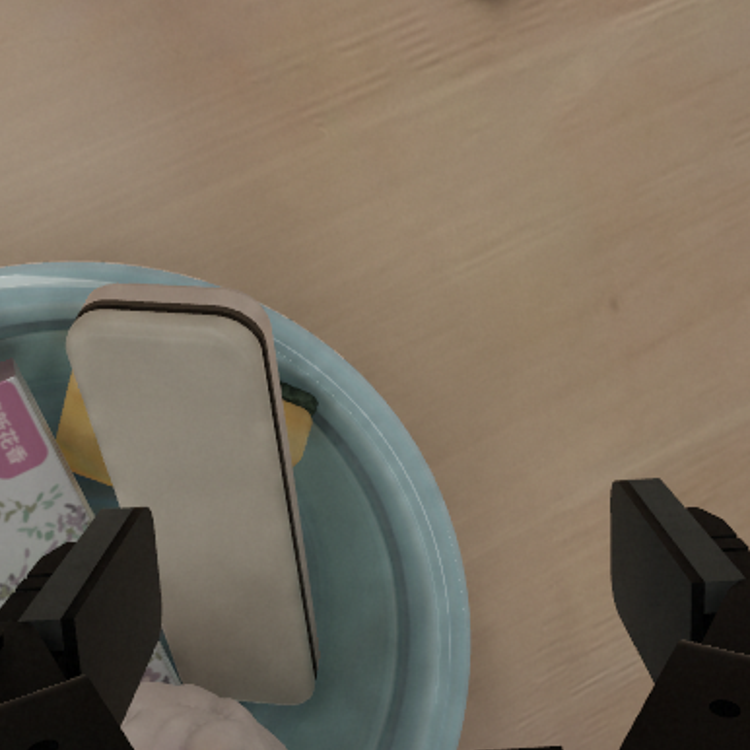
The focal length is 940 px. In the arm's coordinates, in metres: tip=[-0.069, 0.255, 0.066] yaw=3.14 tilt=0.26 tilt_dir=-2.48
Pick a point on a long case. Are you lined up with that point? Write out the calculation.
Long case: at (220, 453)
Where the gripper would land: (298, 440)
Offset right in the image: about -0.022 m
Offset up in the image: about 0.003 m
Image right, in the arm's axes = (cos(yaw), sin(yaw)) = (cos(3.14), sin(3.14)) = (-1.000, 0.002)
Image up, in the arm's axes = (-sin(yaw), cos(yaw)) = (-0.002, -1.000)
Move = offset right * image right + offset up * image up = -0.022 * (-1.000, 0.002) + 0.003 * (-0.002, -1.000) = (0.022, -0.003) m
New position = tip + move = (-0.069, 0.255) + (0.022, -0.003) = (-0.047, 0.252) m
Length of the move = sqrt(0.022^2 + (-0.003)^2) = 0.022 m
Lined up (within 0.02 m)? 0.022 >= 0.02, so no
